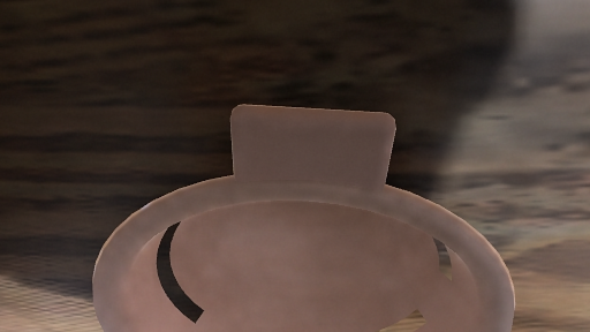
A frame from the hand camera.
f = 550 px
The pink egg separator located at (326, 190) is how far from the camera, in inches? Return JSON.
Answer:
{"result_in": 2.3}
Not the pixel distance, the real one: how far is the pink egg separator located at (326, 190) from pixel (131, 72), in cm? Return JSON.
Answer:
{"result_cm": 4.0}
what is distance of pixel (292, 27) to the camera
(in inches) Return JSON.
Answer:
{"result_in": 2.9}
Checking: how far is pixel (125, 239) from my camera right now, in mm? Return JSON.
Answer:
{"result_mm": 64}
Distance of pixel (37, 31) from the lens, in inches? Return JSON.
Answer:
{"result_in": 3.0}
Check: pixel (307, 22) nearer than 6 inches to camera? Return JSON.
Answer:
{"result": true}
